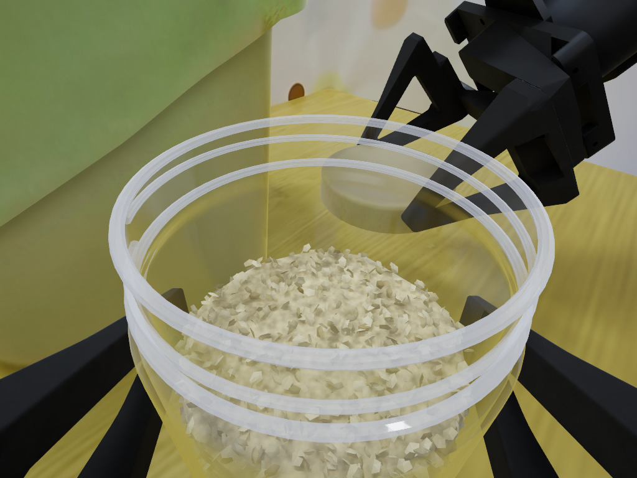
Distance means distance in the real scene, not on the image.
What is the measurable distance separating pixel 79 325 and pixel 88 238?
0.222 feet

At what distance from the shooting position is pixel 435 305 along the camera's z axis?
4.33 inches

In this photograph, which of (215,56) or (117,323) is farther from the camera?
(215,56)

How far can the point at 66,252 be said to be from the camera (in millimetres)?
177

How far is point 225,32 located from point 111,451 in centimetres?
13.9

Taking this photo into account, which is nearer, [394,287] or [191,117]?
[394,287]

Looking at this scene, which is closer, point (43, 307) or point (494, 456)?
point (494, 456)

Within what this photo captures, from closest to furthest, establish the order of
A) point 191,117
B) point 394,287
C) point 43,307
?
point 394,287 < point 191,117 < point 43,307

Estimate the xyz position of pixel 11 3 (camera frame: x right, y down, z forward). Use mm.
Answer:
(-93, -71, 108)

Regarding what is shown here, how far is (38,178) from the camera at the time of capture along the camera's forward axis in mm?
141

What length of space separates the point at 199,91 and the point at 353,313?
11.5 cm

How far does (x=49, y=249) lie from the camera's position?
0.17 meters

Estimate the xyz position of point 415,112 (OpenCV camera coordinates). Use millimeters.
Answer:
(170, -222, 628)

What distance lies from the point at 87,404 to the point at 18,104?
0.11m

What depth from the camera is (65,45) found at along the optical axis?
0.12 metres

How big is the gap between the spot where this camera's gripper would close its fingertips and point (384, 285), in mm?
21

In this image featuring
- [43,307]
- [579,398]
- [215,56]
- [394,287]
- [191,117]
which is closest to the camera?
[579,398]

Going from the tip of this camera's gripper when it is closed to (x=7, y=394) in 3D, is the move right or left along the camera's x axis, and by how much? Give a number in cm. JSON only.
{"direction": "left", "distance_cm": 5.1}

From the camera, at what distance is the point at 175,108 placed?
6.06 inches

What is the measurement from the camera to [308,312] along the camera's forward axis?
103 mm

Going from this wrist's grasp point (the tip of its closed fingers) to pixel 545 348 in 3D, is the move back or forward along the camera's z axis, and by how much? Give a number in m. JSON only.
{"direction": "back", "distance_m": 0.035}

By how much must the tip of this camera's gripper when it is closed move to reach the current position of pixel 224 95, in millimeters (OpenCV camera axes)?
(-44, -85, 49)

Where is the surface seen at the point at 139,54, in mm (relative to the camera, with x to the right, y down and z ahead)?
(-65, -67, 130)

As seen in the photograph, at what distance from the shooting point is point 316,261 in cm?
12.5

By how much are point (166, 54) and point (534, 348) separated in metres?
0.15

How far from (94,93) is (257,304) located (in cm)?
10.0

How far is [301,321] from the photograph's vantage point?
0.341ft
